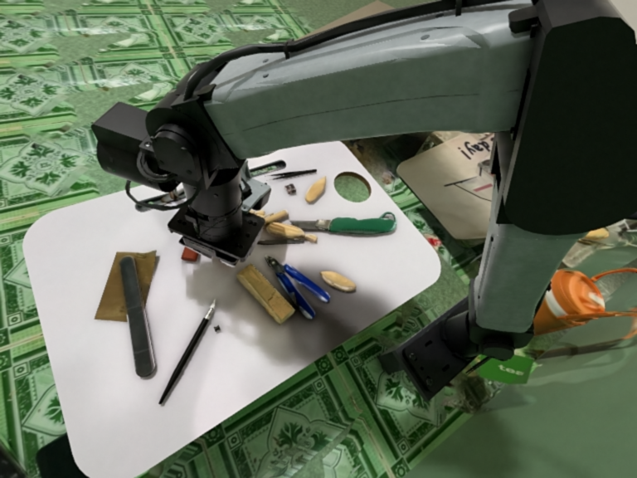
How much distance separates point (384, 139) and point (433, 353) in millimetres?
859

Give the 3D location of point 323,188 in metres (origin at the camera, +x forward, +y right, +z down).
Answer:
(0.563, 0.009, -0.097)

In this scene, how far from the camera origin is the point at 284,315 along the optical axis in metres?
0.409

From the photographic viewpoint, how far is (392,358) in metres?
0.627

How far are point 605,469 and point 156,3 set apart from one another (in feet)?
5.942

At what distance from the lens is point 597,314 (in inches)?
20.91

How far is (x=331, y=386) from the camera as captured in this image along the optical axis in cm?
63.6

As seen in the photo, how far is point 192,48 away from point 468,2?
4.171 feet

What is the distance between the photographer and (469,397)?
0.694 m

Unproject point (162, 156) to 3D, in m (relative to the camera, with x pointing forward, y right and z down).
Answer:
(0.215, -0.114, -0.061)

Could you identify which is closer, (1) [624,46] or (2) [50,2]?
(1) [624,46]

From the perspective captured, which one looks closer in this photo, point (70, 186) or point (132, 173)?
point (132, 173)

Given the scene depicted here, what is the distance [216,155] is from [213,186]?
5.3cm

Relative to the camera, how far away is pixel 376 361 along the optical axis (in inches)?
26.98

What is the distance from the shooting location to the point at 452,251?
90.6cm

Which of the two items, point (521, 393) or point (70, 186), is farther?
point (70, 186)

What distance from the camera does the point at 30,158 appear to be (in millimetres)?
738
